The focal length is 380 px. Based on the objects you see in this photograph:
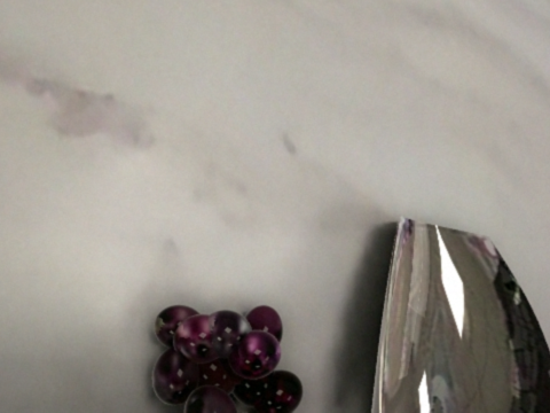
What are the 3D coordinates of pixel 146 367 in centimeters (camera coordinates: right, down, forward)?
(-5.3, 6.6, 15.3)

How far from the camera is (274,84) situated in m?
0.211

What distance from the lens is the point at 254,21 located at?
0.708ft

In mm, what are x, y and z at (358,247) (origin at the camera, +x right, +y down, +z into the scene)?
(44, 22, 208)

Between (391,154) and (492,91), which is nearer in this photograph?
(391,154)

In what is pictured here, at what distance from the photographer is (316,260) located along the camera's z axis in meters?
0.196

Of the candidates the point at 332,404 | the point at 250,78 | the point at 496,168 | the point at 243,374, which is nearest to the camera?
the point at 243,374

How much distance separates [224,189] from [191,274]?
0.044 metres

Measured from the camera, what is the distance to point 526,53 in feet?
1.021

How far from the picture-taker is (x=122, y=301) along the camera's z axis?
0.155 metres

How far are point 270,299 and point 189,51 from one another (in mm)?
133

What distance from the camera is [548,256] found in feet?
0.869

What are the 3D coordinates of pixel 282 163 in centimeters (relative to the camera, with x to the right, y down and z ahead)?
(0.4, -2.3, 20.1)

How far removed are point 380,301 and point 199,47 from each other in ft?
0.537

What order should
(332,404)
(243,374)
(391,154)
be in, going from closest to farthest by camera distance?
(243,374), (332,404), (391,154)

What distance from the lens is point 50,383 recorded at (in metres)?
0.138

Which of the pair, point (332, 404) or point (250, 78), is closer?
point (332, 404)

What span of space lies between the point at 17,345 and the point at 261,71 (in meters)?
0.171

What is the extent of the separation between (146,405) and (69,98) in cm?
13.6

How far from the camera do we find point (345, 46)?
0.783ft

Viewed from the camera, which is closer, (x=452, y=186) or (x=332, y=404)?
(x=332, y=404)

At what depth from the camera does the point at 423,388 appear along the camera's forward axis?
19.7 cm

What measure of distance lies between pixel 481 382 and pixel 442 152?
0.133m
